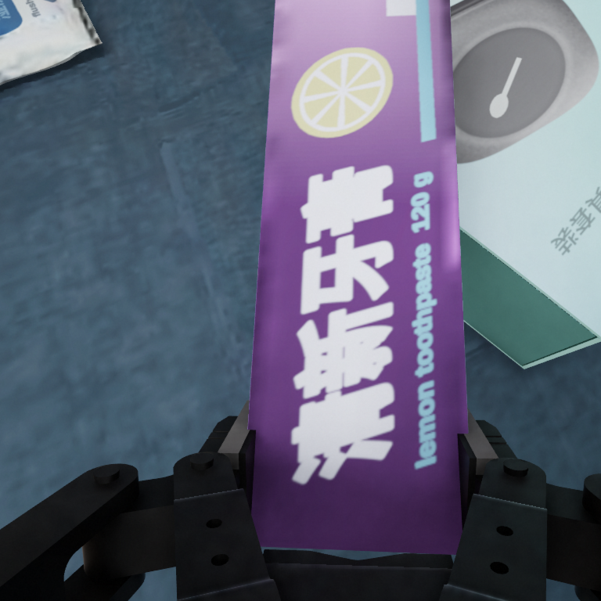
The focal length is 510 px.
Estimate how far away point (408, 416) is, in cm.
12.9
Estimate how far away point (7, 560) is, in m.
0.079
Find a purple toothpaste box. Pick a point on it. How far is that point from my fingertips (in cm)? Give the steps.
Where the fingertips would meet: at (355, 437), depth ≈ 15.0 cm
Purple toothpaste box: at (344, 428), depth ≈ 12.8 cm
Ahead = object depth − fingertip depth = 12.8 − 15.0 = -2.2 cm
Right of the fingertips ≈ -0.4 cm
Down from the fingertips ≈ -0.8 cm
Distance = √(ahead² + right² + down²) = √((-2.2)² + (-0.4)² + (-0.8)²) = 2.4 cm
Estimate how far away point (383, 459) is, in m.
0.126
